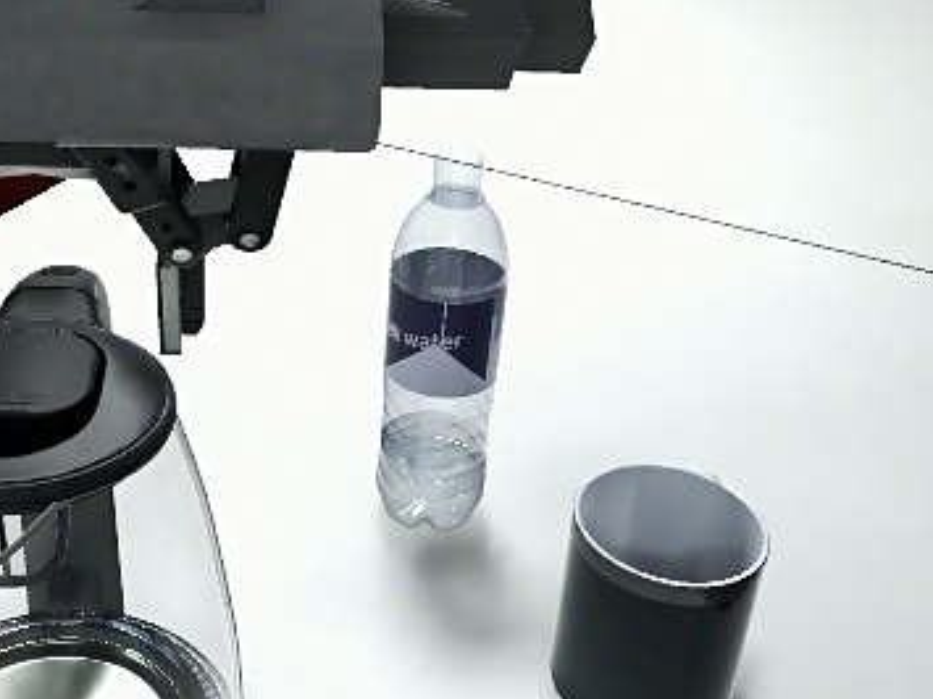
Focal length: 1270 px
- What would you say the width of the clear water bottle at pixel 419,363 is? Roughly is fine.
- 0.06 m.
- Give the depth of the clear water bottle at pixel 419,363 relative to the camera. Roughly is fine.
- 0.67 m.
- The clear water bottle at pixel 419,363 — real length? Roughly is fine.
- 0.21 m.
